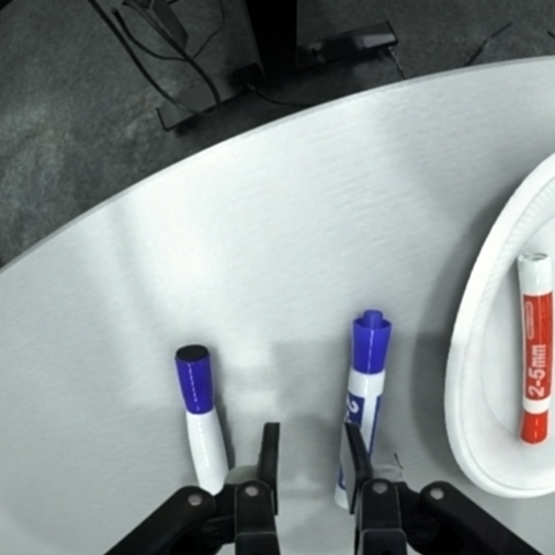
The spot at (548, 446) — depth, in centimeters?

17.1 centimeters

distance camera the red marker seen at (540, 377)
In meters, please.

0.150 meters

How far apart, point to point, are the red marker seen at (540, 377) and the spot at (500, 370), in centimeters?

2.4 centimeters

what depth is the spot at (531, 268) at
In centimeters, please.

14.1 centimeters

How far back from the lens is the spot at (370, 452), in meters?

0.167 meters

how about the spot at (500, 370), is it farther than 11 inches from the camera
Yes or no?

No

